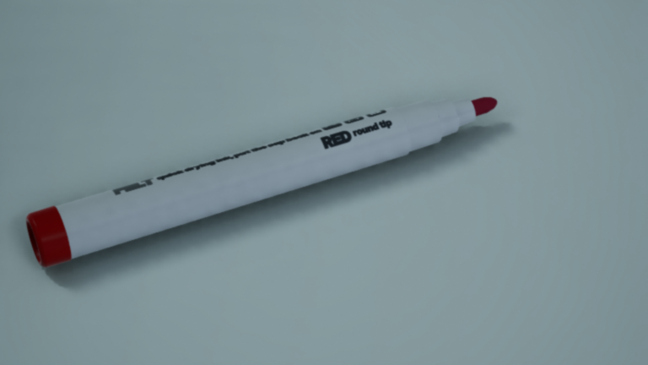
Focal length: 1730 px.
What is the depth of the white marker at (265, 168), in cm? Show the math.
Physical size ≈ 12.0 cm
Endpoints: (31, 242), (493, 98)
Size in the image = √((493 - 31)² + (242 - 98)²) = 484 px
Depth = focal length × physical size / size in the image = 1730 × 12.0 / 484 = 42.9 cm
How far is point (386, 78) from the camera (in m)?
0.450
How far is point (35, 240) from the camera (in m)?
0.405
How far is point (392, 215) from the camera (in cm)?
41.4
